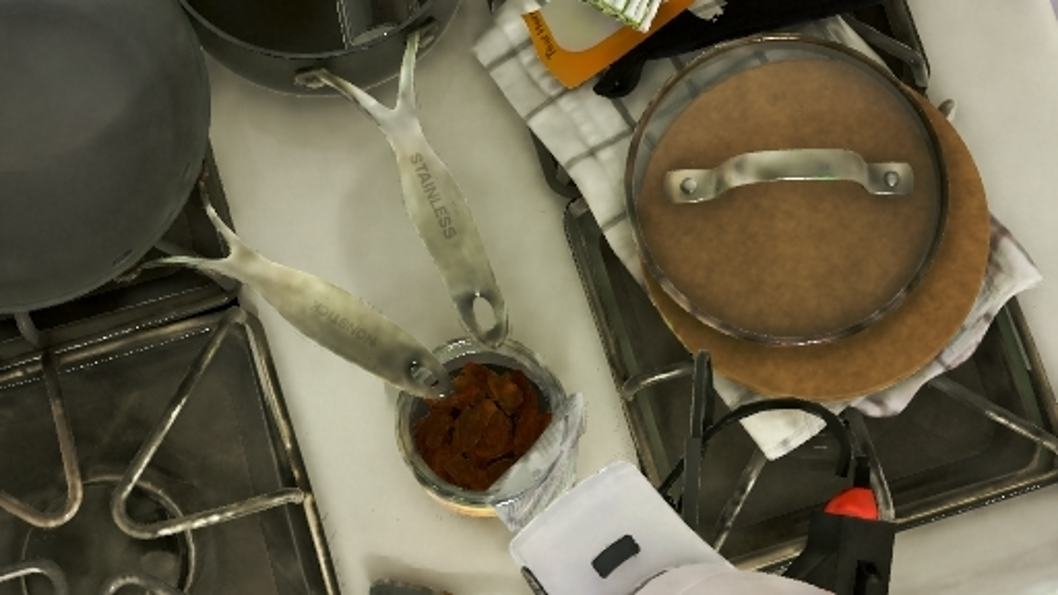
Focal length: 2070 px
Prompt: In this image, is the glass lid narrower than 2.7 inches? Answer yes or no.
Response: no

Prompt: how far is it the grey frying pan seen at column 87, row 116 to the stove grate seen at column 141, row 459
Round it.
Response: 7 inches

Prompt: Tell me how far into the scene the glass lid sits, measured from the camera. Round it.
Response: 41 inches

